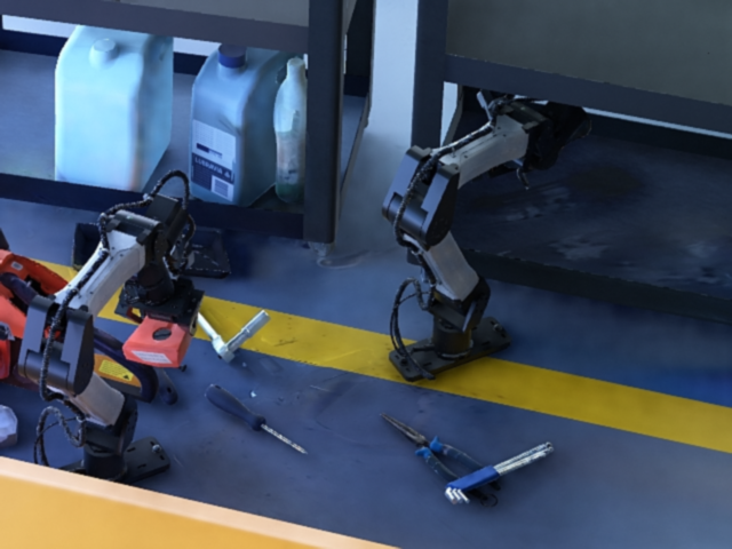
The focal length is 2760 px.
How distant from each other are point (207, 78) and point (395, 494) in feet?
2.559

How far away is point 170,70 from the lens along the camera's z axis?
15.229 ft

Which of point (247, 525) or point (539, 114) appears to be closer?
point (247, 525)

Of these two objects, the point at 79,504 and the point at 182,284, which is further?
the point at 182,284

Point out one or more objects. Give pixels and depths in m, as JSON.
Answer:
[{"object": "dark screwdriver", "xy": [233, 404], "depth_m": 4.352}, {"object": "long nose pliers", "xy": [442, 468], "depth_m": 4.279}, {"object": "orange cover", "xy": [150, 335], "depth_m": 4.242}, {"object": "ratchet", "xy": [228, 353], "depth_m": 4.437}]

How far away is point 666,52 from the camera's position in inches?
173.01

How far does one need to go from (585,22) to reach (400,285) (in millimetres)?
517

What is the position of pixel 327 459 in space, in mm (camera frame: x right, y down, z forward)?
(-60, 288, 4305)

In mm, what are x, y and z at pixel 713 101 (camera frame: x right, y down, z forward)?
(541, -270, 4301)

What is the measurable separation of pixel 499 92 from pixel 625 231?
38.4 cm

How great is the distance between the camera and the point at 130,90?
176.66 inches

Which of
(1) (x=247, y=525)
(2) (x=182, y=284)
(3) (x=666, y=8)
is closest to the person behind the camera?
(1) (x=247, y=525)

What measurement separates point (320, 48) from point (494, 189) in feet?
1.701

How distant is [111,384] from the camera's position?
4.392 metres

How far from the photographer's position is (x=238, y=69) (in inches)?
177.43

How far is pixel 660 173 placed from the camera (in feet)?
15.655

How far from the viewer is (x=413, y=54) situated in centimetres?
511.4

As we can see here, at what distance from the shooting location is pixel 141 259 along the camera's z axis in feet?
13.244
